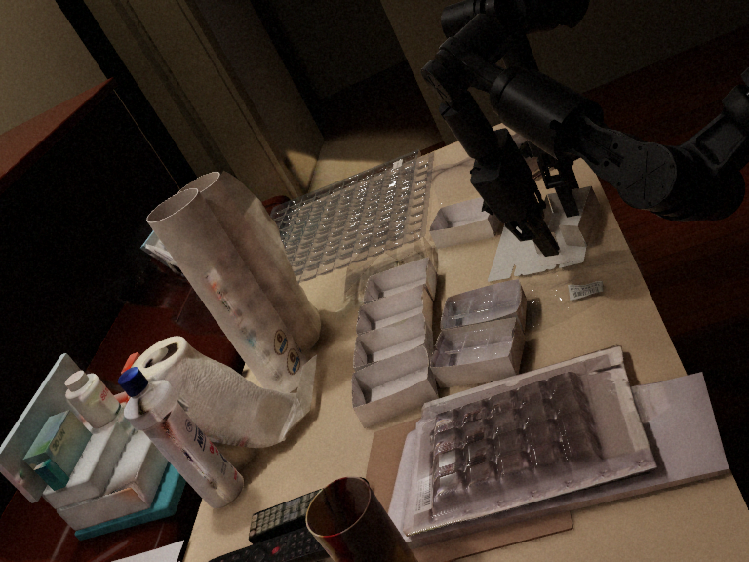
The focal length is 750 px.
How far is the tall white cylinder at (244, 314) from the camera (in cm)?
123.0
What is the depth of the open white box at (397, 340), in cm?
123.4
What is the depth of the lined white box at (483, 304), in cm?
120.7
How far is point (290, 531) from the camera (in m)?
0.988
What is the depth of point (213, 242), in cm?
114.7
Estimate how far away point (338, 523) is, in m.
0.807
